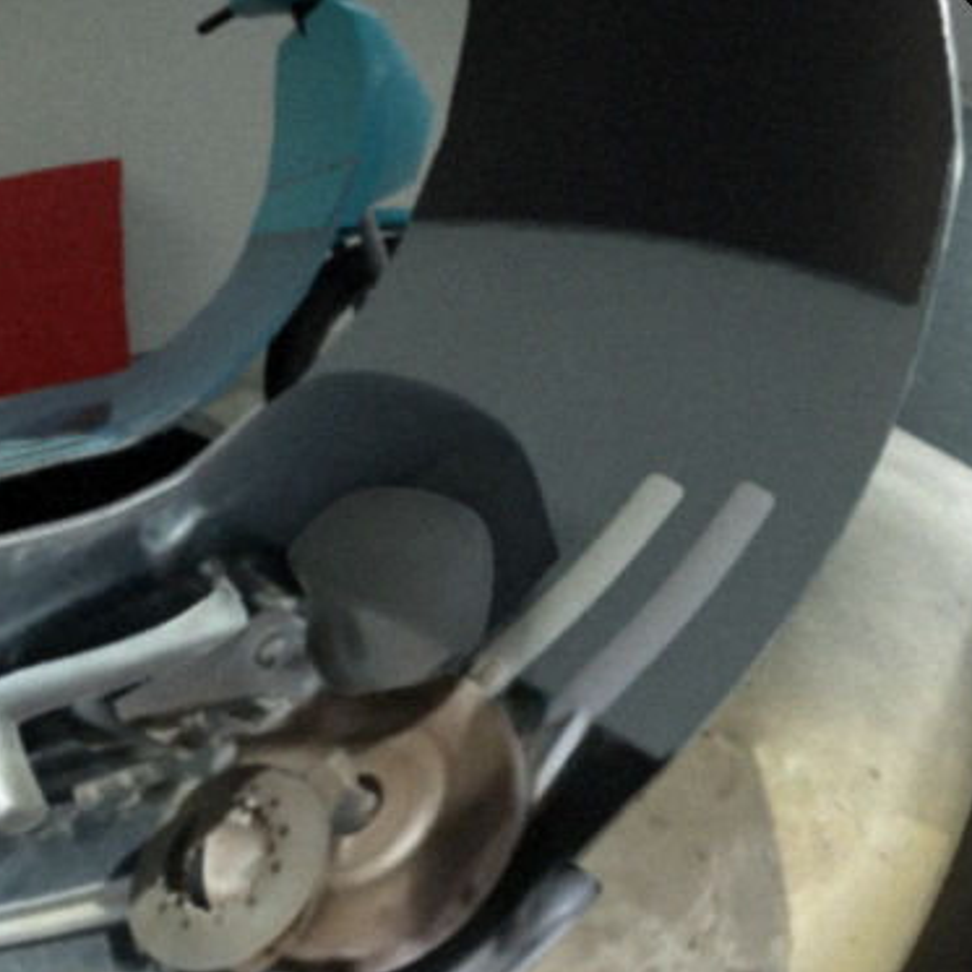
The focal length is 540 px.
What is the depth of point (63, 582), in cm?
21.5
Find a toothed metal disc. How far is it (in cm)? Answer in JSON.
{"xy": [272, 926], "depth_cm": 13.0}
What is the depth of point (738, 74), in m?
0.167
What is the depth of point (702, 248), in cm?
21.1
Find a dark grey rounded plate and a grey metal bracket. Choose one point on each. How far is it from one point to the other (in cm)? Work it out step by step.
Dark grey rounded plate: at (428, 587), depth ≈ 16.4 cm
Grey metal bracket: at (243, 689), depth ≈ 19.2 cm
Offset across the image ≈ 7.9 cm
Depth offset = 19.2 − 16.4 = 2.8 cm
Straight-line distance = √(offset across the image² + depth offset²) = √(7.9² + 2.8²) = 8.4 cm
